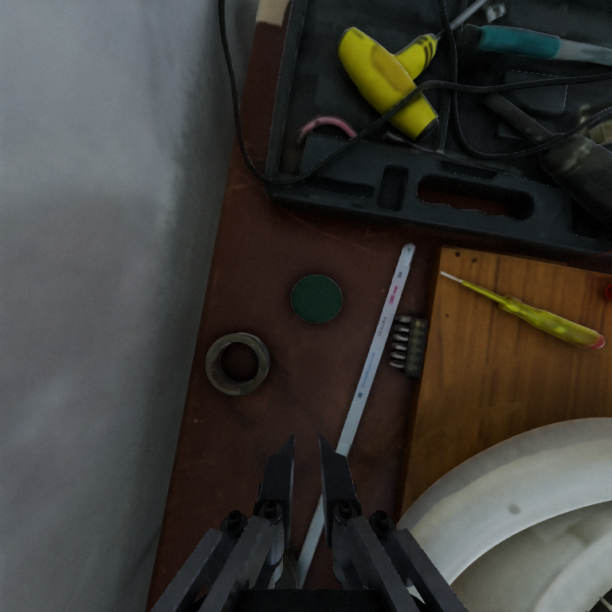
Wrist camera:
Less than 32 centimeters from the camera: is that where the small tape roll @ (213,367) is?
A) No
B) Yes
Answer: B) Yes
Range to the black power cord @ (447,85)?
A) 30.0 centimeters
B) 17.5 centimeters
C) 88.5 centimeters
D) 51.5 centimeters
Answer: B) 17.5 centimeters
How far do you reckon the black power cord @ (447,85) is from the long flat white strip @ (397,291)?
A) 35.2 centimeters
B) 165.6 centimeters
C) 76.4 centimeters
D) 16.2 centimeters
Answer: D) 16.2 centimeters
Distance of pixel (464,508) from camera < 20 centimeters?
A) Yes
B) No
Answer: A) Yes
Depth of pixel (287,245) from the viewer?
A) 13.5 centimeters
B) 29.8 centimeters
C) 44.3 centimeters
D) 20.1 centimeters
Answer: D) 20.1 centimeters
